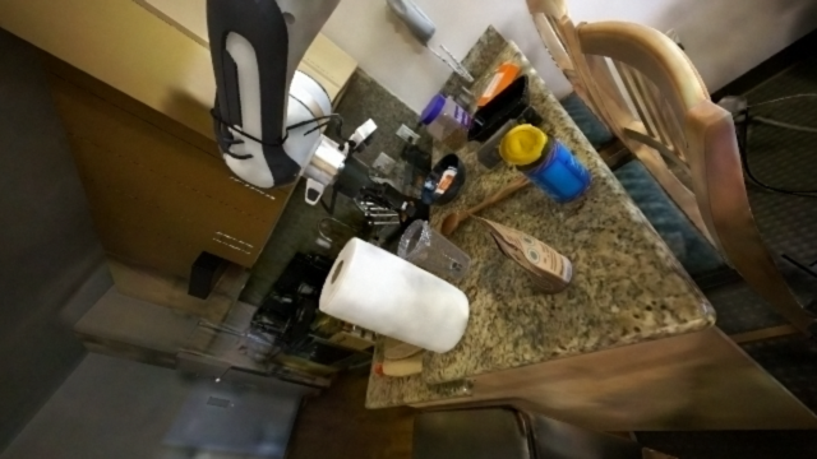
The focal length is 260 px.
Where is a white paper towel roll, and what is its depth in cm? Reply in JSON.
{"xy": [356, 290], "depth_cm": 44.2}
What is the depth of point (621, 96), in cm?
66.7
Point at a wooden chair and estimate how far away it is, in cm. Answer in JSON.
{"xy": [682, 98], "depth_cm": 33.4}
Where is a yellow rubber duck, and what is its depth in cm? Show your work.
Position in the image: (513, 151)
Opposite edges: (504, 135), (541, 154)
Apparent size = sqrt((541 - 504)^2 + (154 - 135)^2) = 42 px
Actual size: about 6.5 cm
Distance = focal length * actual size / apparent size = 260 * 6.5 / 42 = 40.2 cm
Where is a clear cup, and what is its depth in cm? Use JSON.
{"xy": [429, 244], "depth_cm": 54.3}
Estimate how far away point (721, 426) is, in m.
0.765
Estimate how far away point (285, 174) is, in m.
0.344
